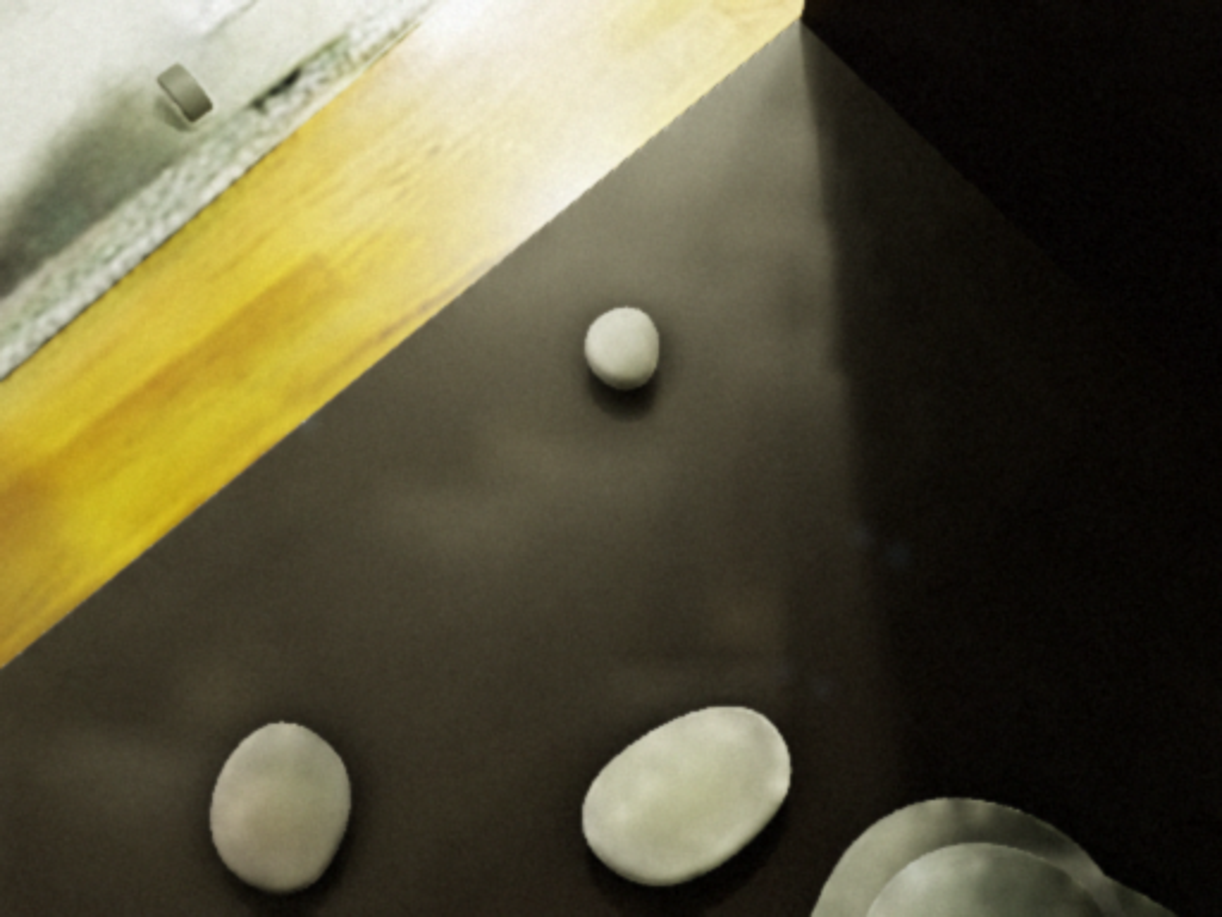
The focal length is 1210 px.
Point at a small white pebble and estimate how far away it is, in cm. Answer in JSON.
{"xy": [626, 342], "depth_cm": 32.1}
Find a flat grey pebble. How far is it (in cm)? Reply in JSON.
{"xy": [275, 815], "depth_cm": 29.3}
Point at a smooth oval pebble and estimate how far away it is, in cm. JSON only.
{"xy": [710, 815], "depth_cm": 29.1}
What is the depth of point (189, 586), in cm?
31.9
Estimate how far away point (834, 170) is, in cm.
34.6
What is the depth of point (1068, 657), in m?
0.31
